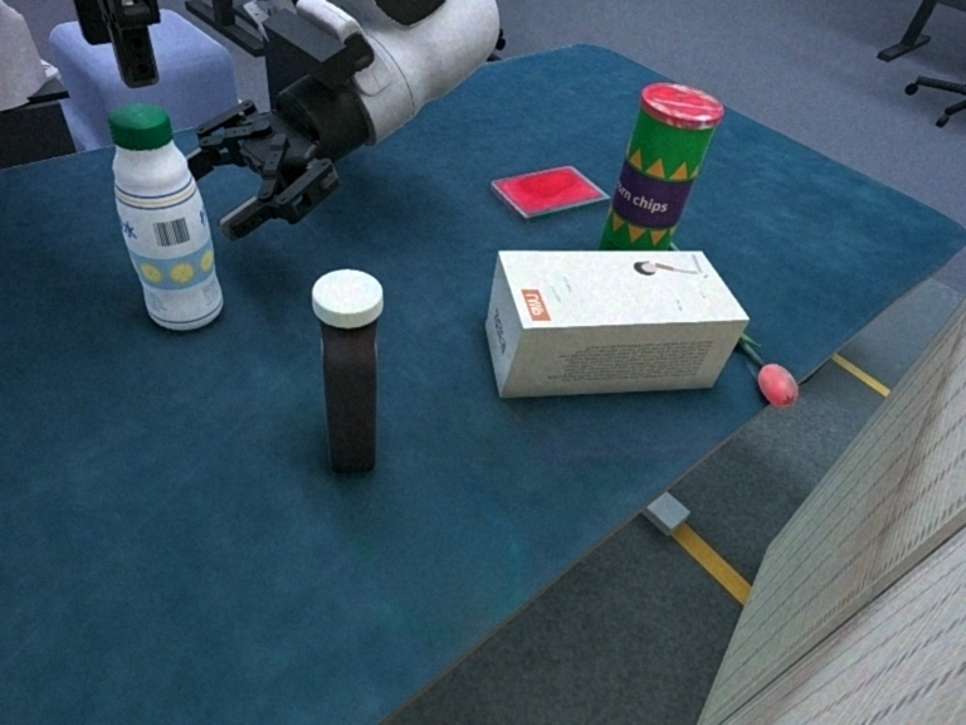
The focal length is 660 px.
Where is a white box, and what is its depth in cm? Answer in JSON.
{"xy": [552, 351], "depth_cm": 55.8}
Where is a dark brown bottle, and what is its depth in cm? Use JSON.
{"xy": [344, 345], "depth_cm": 42.7}
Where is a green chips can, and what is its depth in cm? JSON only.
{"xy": [645, 217], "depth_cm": 64.6}
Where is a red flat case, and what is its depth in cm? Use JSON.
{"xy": [570, 198], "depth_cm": 83.2}
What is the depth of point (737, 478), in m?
1.52
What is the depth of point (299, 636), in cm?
43.0
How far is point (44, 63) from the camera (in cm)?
90.5
